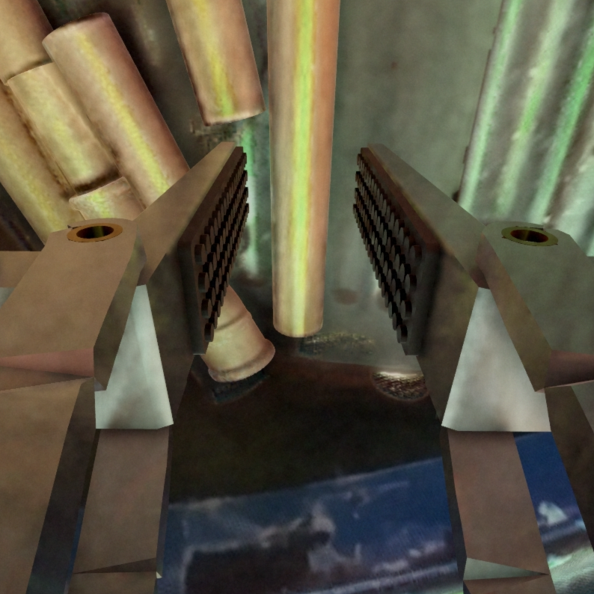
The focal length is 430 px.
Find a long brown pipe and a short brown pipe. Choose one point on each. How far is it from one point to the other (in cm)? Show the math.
Long brown pipe: pixel (297, 164), depth ≈ 12.8 cm
Short brown pipe: pixel (84, 70), depth ≈ 11.5 cm
Gap across the image ≈ 6.1 cm
Depth gap = 12.8 - 11.5 = 1.3 cm
Distance = √(gap across the image² + depth gap²) = √(6.1² + 1.3²) = 6.2 cm
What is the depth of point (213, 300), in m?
0.073
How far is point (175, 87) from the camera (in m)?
0.135
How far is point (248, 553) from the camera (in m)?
0.134
